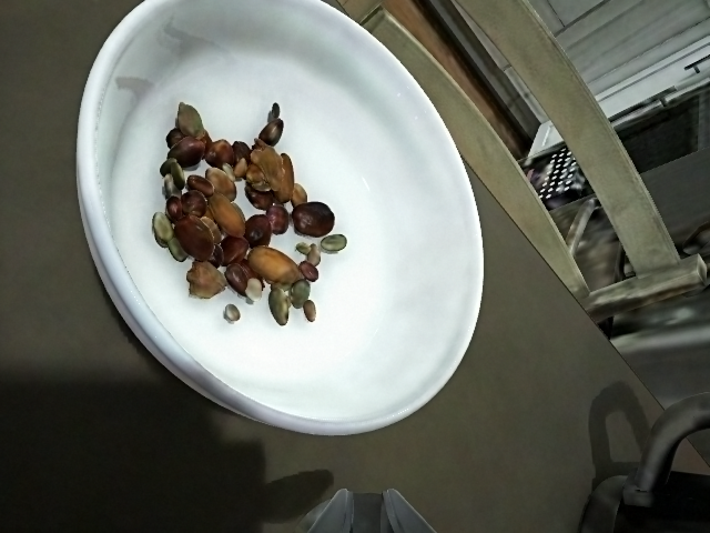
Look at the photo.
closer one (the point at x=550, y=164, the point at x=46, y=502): The point at x=46, y=502
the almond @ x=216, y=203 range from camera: 21 cm
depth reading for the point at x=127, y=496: 18 cm
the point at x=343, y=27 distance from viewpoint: 22 cm
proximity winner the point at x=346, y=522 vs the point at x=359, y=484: The point at x=346, y=522
